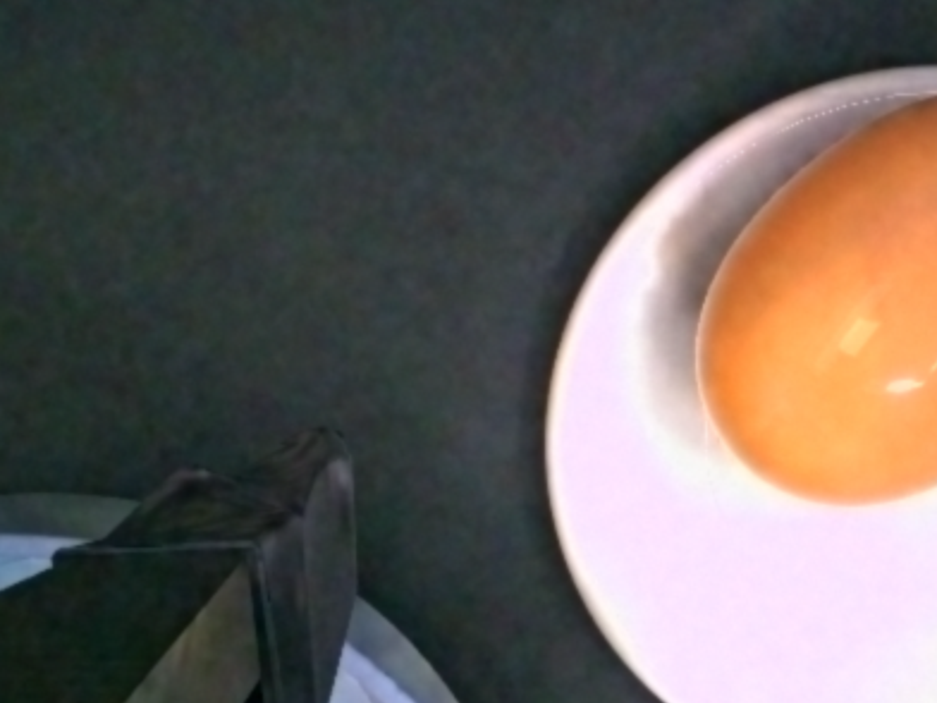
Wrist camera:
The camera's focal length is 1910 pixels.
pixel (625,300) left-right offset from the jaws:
left: 0.3 cm
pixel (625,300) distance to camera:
25.1 cm
